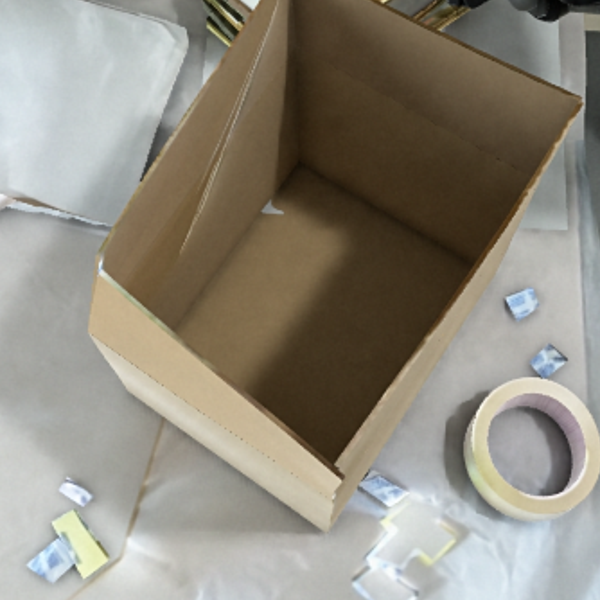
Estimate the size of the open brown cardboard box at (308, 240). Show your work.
True size ~ 35.8 cm
Opposite edges: (185, 432), (444, 32)
Size in pixels = sqrt((444 - 185)**2 + (432 - 32)**2) = 477 px
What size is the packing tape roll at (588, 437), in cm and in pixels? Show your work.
True size ~ 11.3 cm
Opposite edges: (477, 490), (587, 408)
Size in pixels = sqrt((587 - 477)**2 + (490 - 408)**2) = 137 px
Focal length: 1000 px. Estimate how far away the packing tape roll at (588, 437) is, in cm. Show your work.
Distance = focal length * true size / size in pixels = 1000 * 11.3 / 137 = 82.5 cm
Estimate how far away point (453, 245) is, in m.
0.933
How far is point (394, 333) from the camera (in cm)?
92.1
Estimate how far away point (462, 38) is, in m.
1.045
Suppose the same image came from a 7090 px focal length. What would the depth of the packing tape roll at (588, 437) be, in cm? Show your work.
Distance = focal length * true size / size in pixels = 7090 * 11.3 / 137 = 584.8 cm
